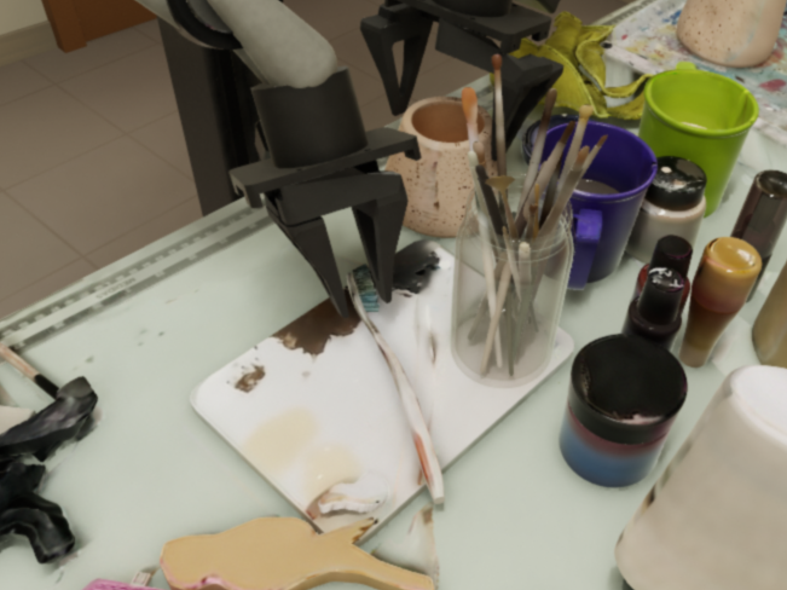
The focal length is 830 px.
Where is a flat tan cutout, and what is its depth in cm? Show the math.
Pixel: (250, 568)
Endpoints: (159, 562), (385, 562)
Size in the image = 385 - 159 = 226 px
Actual size ≈ 11.4 cm
Depth = focal length × actual size / size in the image = 830 × 11.4 / 226 = 41.9 cm
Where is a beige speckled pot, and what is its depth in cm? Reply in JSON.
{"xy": [727, 22], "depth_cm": 80.2}
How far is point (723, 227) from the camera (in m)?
0.67
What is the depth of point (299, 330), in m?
0.54
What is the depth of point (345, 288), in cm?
57.3
